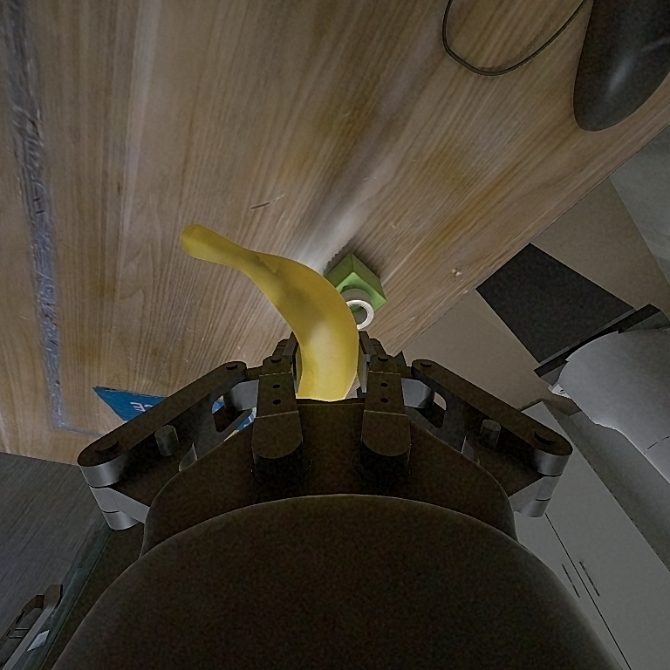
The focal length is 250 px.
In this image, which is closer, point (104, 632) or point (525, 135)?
point (104, 632)

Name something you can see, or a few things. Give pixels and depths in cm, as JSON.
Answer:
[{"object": "green block", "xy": [346, 277], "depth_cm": 26.5}, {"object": "yellow banana", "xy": [332, 342], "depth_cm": 12.4}]

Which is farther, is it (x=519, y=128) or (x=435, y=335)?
(x=435, y=335)

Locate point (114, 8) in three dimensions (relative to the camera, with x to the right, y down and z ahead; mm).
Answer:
(-157, -233, 178)

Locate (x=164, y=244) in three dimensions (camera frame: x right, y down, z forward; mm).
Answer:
(-197, -104, 289)

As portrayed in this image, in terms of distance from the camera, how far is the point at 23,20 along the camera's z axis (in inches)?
7.13

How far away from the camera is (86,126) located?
22.0cm

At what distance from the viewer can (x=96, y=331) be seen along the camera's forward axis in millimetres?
371

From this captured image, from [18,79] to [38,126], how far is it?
0.098ft

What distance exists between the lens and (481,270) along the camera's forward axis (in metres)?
0.318

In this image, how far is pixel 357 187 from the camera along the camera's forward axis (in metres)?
0.254

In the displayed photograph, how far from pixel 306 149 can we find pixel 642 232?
1720 mm

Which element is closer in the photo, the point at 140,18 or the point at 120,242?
the point at 140,18

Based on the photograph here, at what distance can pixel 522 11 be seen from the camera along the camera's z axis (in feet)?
0.599

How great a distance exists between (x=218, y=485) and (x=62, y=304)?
1.475 ft

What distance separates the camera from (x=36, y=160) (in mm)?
235

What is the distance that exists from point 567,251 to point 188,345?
1.639 m

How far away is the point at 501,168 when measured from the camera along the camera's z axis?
0.807 ft
